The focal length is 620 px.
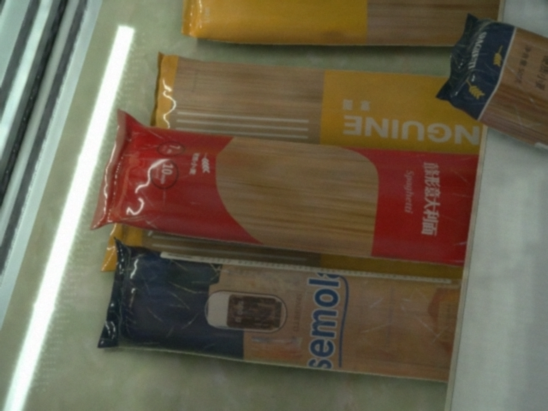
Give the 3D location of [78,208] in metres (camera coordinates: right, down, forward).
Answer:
(-0.148, 0.002, 0.471)

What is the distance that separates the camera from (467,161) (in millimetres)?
433

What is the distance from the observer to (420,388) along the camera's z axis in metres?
0.432

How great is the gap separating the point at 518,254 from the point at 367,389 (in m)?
0.141

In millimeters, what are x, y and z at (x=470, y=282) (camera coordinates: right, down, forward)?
(117, 46, 369)

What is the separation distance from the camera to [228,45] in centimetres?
50.6

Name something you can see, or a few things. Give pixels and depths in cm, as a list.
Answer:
- blue tan pasta bag [416,310]: 41.1 cm

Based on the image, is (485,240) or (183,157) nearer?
(485,240)

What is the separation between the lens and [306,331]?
0.416 m

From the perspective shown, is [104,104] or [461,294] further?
[104,104]

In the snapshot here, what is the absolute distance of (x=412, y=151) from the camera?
443 mm

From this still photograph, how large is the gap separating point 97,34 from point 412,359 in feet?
1.155

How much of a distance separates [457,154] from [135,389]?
280 mm

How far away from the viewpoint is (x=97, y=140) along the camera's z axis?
19.11 inches

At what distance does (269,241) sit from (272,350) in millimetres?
74

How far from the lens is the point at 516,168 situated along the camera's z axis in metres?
0.387

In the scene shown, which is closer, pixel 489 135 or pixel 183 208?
pixel 489 135

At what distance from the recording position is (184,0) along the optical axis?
49.1 cm
